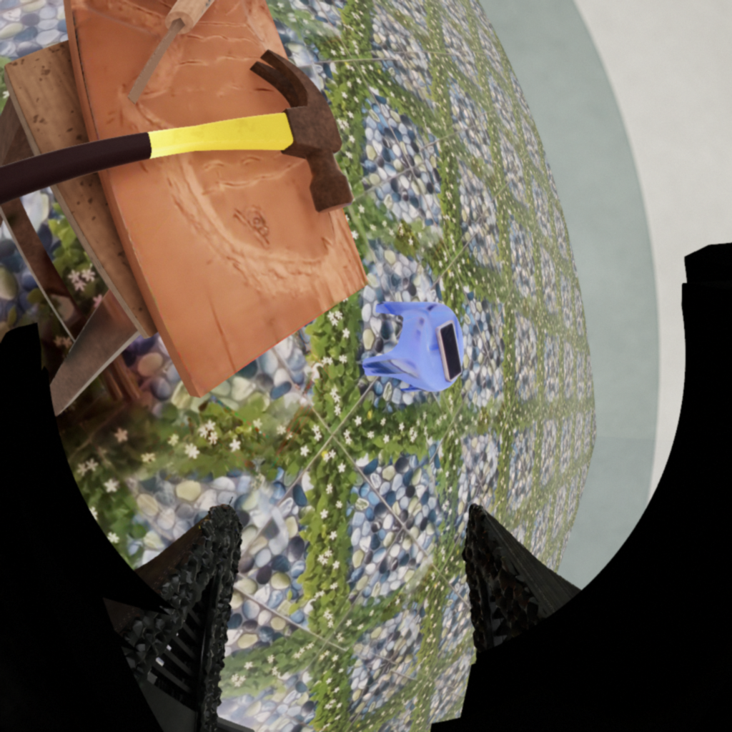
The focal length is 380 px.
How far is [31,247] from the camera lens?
0.765 feet

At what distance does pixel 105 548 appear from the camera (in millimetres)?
12

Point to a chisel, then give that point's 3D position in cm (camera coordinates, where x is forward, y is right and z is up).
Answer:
(194, 9), at (15.6, -11.7, 24.3)

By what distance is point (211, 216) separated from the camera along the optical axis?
0.21 metres

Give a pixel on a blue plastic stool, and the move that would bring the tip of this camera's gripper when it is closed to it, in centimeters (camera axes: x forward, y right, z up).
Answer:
(413, 364), offset (73.1, 11.0, 5.1)

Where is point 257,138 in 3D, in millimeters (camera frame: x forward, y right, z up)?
(209, -70, 148)

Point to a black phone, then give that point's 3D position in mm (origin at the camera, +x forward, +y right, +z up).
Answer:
[446, 345], at (883, 191, 48)

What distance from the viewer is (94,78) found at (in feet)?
0.46

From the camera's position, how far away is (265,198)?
0.779 feet

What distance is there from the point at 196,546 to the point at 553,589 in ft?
0.27

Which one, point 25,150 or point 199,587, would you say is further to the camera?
point 25,150

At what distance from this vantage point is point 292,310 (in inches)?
10.10

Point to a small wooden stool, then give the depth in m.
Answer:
(82, 199), 0.165 m

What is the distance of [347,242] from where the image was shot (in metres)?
0.29

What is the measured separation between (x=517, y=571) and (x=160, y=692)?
8.2cm

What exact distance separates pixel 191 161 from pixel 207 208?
34 mm

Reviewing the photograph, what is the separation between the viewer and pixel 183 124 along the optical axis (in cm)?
18.8

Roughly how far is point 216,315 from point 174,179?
0.294ft

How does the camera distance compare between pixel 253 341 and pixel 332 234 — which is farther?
pixel 332 234

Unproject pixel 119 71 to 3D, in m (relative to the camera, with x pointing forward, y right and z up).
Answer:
(0.149, -0.154, 0.184)

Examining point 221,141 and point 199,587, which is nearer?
point 199,587
